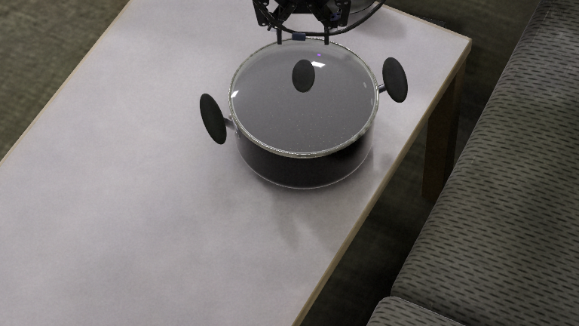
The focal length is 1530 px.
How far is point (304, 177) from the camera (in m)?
2.367
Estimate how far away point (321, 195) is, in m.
2.406
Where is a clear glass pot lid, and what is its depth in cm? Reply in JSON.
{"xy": [290, 105], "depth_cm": 234.2}
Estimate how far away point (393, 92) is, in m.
2.390
